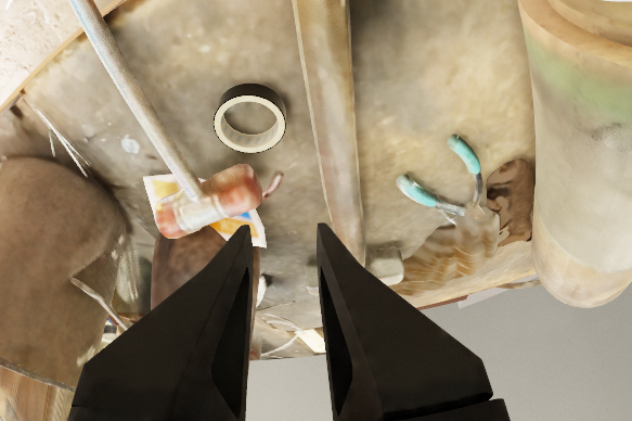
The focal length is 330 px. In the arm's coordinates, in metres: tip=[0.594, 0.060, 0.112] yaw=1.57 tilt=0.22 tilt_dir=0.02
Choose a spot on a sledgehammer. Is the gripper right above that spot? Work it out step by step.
Sledgehammer: at (333, 142)
Spot straight below the gripper: (282, 75)
Error right in the image ≈ 0.030 m
Error up in the image ≈ -0.032 m
Image right, in the arm's axes = (cos(yaw), sin(yaw)) = (cos(1.57), sin(1.57)) = (0.001, 1.000)
Image up, in the arm's axes = (-sin(yaw), cos(yaw)) = (-1.000, 0.001)
Move = error right × image right + error up × image up = 0.030 × (0.001, 1.000) + (-0.032) × (-1.000, 0.001) = (0.032, 0.030) m
Goal = tip + move = (0.594, 0.060) + (0.032, 0.030) = (0.626, 0.090) m
Length of the move = √(0.032² + 0.030²) = 0.044 m
Lined up (within 0.02 m)? 0.044 ≥ 0.02, so no
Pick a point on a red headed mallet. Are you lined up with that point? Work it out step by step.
Red headed mallet: at (218, 192)
Spot straight below the gripper: (282, 75)
Error right in the image ≈ -0.047 m
Error up in the image ≈ -0.070 m
Image right, in the arm's axes = (cos(yaw), sin(yaw)) = (cos(1.57), sin(1.57)) = (0.001, 1.000)
Image up, in the arm's axes = (-sin(yaw), cos(yaw)) = (-1.000, 0.001)
Move = error right × image right + error up × image up = -0.047 × (0.001, 1.000) + (-0.070) × (-1.000, 0.001) = (0.070, -0.047) m
Goal = tip + move = (0.594, 0.060) + (0.070, -0.047) = (0.664, 0.013) m
Length of the move = √(0.070² + (-0.047)²) = 0.084 m
Lined up (within 0.02 m)? 0.084 ≥ 0.02, so no
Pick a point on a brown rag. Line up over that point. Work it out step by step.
Brown rag: at (434, 259)
Spot straight below the gripper: (282, 75)
Error right in the image ≈ 0.161 m
Error up in the image ≈ -0.207 m
Image right, in the arm's axes = (cos(yaw), sin(yaw)) = (cos(1.57), sin(1.57)) = (0.001, 1.000)
Image up, in the arm's axes = (-sin(yaw), cos(yaw)) = (-1.000, 0.001)
Move = error right × image right + error up × image up = 0.161 × (0.001, 1.000) + (-0.207) × (-1.000, 0.001) = (0.207, 0.161) m
Goal = tip + move = (0.594, 0.060) + (0.207, 0.161) = (0.801, 0.221) m
Length of the move = √(0.207² + 0.161²) = 0.262 m
Lined up before the move (within 0.02 m)? 0.262 ≥ 0.02, so no
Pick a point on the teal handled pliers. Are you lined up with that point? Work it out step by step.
Teal handled pliers: at (453, 141)
Spot straight below the gripper: (282, 75)
Error right in the image ≈ 0.127 m
Error up in the image ≈ -0.047 m
Image right, in the arm's axes = (cos(yaw), sin(yaw)) = (cos(1.57), sin(1.57)) = (0.001, 1.000)
Image up, in the arm's axes = (-sin(yaw), cos(yaw)) = (-1.000, 0.001)
Move = error right × image right + error up × image up = 0.127 × (0.001, 1.000) + (-0.047) × (-1.000, 0.001) = (0.047, 0.127) m
Goal = tip + move = (0.594, 0.060) + (0.047, 0.127) = (0.641, 0.187) m
Length of the move = √(0.047² + 0.127²) = 0.135 m
Lined up (within 0.02 m)? 0.135 ≥ 0.02, so no
